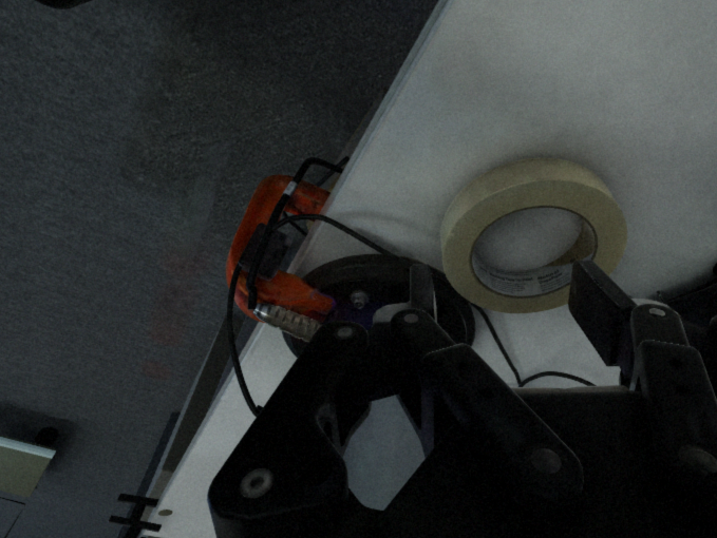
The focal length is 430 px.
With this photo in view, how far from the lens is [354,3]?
0.85 metres

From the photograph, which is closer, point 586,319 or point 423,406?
point 423,406

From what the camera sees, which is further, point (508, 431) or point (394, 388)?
point (394, 388)

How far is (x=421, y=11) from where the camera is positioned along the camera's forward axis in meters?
0.84

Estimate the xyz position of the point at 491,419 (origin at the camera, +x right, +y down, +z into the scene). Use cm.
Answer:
(2.5, 2.8, 8.0)

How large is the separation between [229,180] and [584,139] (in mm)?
1057

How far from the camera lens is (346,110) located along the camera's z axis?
100.2 cm

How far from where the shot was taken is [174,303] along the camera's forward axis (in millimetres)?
1550

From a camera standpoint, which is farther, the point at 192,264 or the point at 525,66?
the point at 192,264

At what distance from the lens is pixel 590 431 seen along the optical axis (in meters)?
0.08

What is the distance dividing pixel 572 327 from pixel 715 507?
31.9 cm

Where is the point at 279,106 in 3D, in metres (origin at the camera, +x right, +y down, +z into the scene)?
(-0.179, -0.381, 1.013)

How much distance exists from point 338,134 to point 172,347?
44.60 inches

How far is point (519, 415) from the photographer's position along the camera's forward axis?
0.08 m

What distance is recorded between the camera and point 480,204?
9.81 inches

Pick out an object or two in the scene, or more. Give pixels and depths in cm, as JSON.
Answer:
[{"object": "beige masking tape", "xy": [604, 246], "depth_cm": 26.1}]

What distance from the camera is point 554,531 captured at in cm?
6.7

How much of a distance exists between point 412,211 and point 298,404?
211 millimetres
